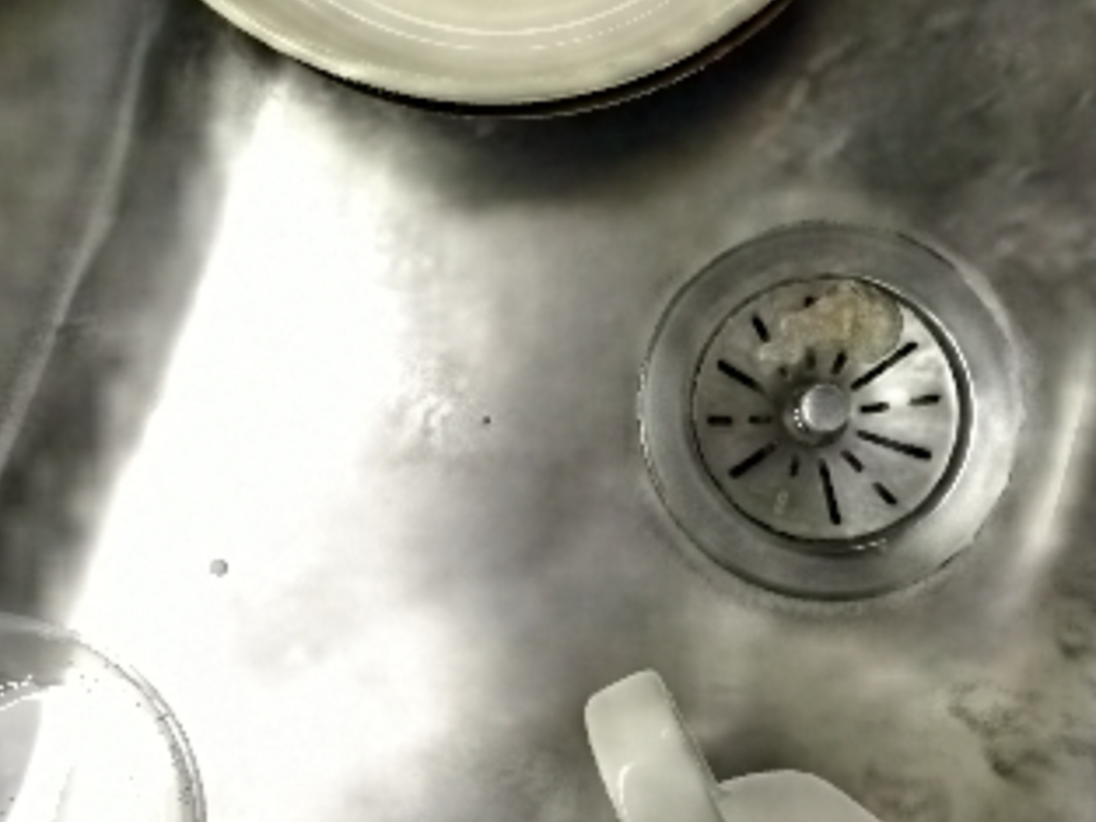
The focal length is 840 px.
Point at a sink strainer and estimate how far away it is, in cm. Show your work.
Location: (803, 452)
Edges: (694, 411), (959, 411)
Size in the image = 959 − 694 = 265 px
Actual size ≈ 8.2 cm
Depth = focal length × actual size ÷ size in the image = 840 × 8.2 ÷ 265 = 26.0 cm
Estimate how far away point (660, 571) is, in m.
0.25
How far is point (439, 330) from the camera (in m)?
0.26
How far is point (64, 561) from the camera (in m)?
0.25
